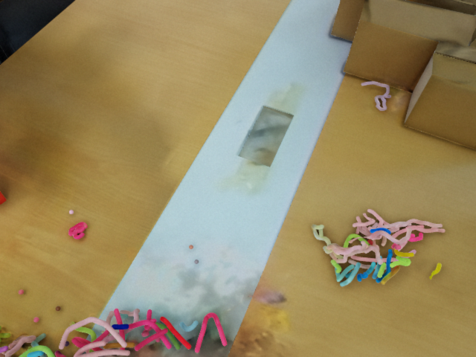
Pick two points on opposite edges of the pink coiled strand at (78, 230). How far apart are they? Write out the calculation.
Real span ≈ 2.9 cm
Opposite edges: (70, 236), (86, 226)
Apparent span = √((86 - 70)² + (236 - 226)²) = 19 px
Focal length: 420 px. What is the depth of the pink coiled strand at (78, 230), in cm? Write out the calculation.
Depth = focal length · real span / apparent span = 420 · 2.9 / 19 = 64.1 cm
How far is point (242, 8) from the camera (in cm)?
108.1
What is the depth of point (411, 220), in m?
0.716
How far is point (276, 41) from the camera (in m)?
1.010
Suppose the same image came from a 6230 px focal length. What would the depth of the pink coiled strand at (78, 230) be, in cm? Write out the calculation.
Depth = focal length · real span / apparent span = 6230 · 2.9 / 19 = 950.9 cm
